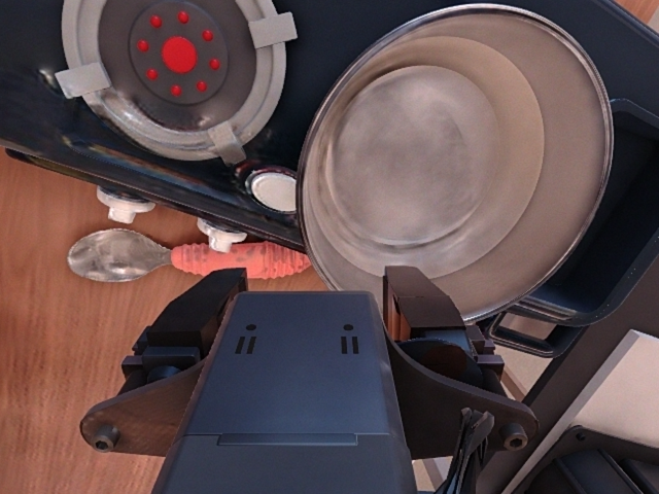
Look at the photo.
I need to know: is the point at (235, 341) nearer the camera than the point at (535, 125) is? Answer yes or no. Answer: Yes
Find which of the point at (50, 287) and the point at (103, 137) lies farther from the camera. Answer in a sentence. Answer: The point at (50, 287), it's more distant.
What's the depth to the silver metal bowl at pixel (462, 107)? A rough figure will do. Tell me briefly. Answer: Looks like 18 centimeters.
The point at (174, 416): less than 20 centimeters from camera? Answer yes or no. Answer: Yes
